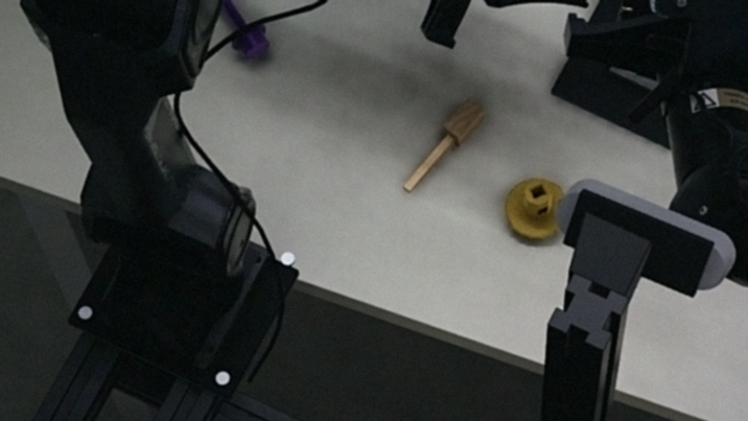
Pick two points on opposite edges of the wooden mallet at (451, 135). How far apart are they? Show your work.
Actual span ≈ 7.8 cm
Endpoints: (403, 188), (479, 105)
Apparent span = √((479 - 403)² + (188 - 105)²) = 113 px
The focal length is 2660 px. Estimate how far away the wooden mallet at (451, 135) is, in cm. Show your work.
Depth = focal length × actual span / apparent span = 2660 × 7.8 / 113 = 183.6 cm
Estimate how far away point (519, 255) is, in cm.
182.9
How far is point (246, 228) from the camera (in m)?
1.671
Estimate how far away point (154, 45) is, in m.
1.418
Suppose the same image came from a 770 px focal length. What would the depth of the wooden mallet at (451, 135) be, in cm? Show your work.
Depth = focal length × actual span / apparent span = 770 × 7.8 / 113 = 53.2 cm
